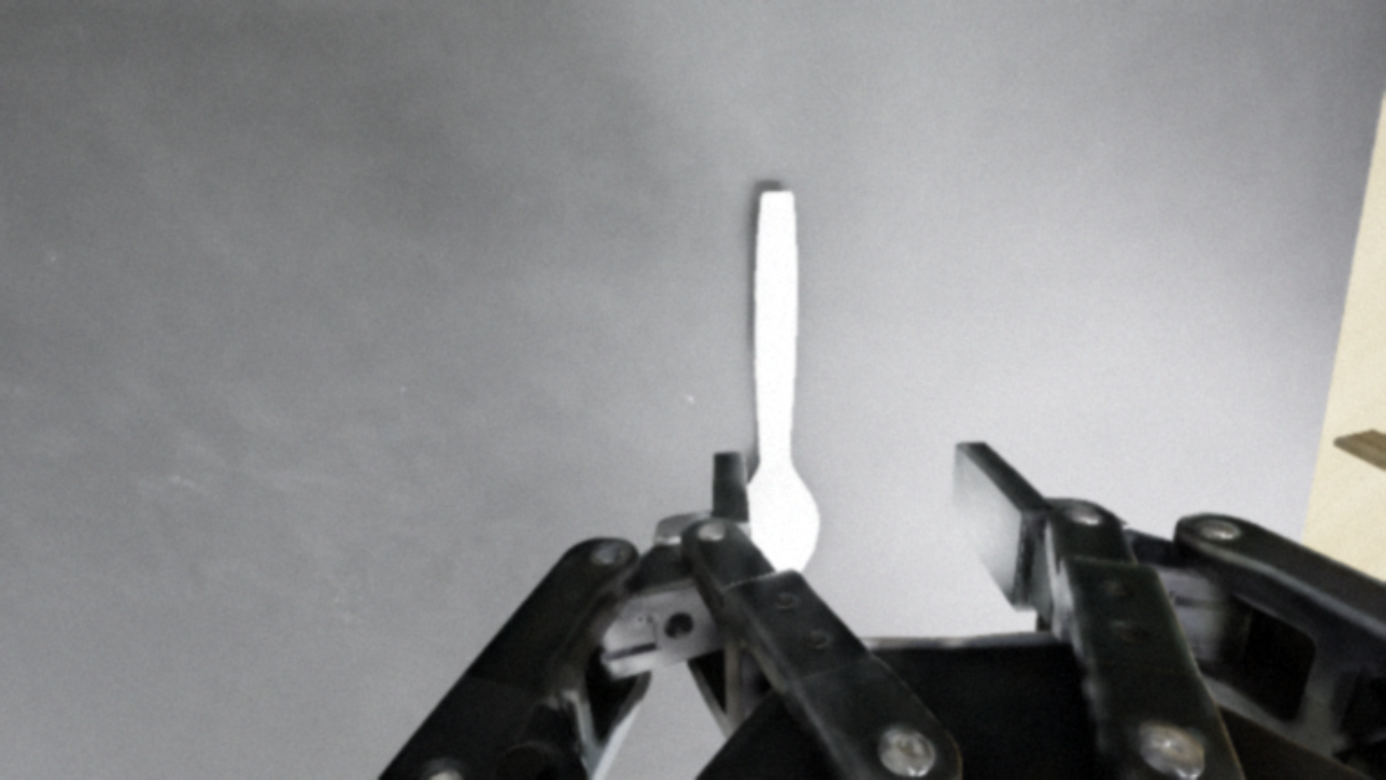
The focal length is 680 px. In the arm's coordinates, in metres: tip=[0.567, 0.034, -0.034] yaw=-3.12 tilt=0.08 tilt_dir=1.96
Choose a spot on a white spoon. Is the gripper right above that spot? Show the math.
White spoon: pixel (789, 508)
Spot straight below the gripper: (802, 383)
Gap right in the image: about -0.007 m
Gap up in the image: about -0.041 m
Image right, in the arm's axes = (cos(yaw), sin(yaw)) = (cos(-3.12), sin(-3.12)) = (-1.000, -0.022)
Image up, in the arm's axes = (-sin(yaw), cos(yaw)) = (0.022, -1.000)
Move = gap right * image right + gap up * image up = -0.007 * (-1.000, -0.022) + (-0.041) * (0.022, -1.000) = (0.006, 0.041) m
Target = tip + move = (0.567, 0.034) + (0.006, 0.041) = (0.573, 0.075) m
Distance to move = sqrt(0.006^2 + 0.041^2) = 0.041 m
Lined up (within 0.02 m)? 0.041 >= 0.02, so no
